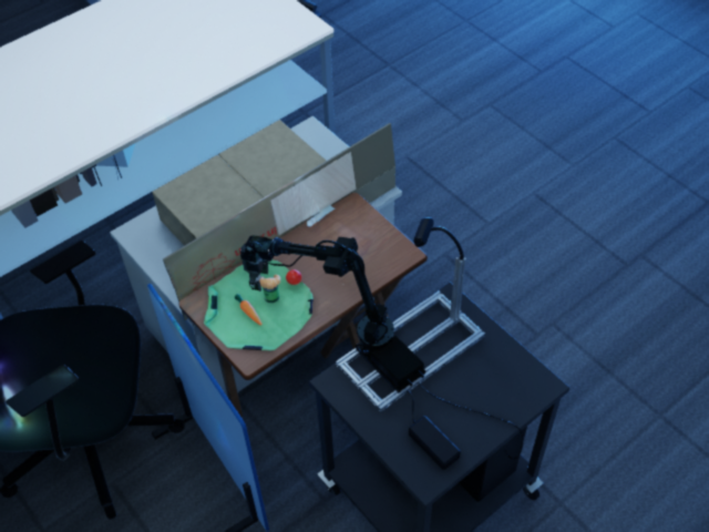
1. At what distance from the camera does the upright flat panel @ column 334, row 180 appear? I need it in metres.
2.9 m, roughly.
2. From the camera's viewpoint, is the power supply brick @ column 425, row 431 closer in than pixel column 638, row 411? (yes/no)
yes
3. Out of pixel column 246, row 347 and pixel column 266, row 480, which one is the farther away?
Farther: pixel column 266, row 480
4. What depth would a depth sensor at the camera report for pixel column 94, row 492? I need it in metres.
Roughly 3.1 m from the viewpoint.
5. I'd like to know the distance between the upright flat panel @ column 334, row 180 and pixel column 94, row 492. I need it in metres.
Just about 1.3 m.
